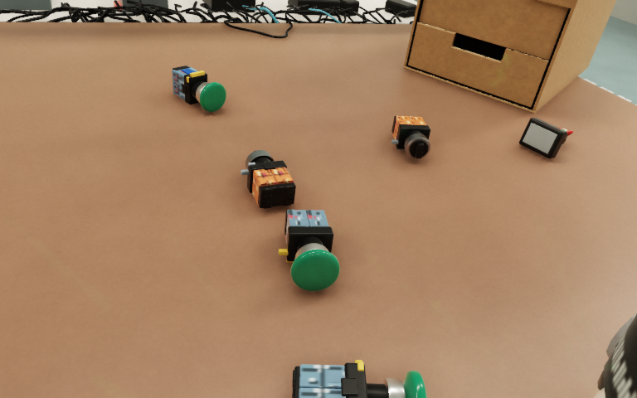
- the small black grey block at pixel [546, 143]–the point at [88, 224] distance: 22.0 in
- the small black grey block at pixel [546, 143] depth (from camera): 26.4 in
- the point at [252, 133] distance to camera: 25.3 in
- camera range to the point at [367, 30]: 43.2 in
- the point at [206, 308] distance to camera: 15.5 in
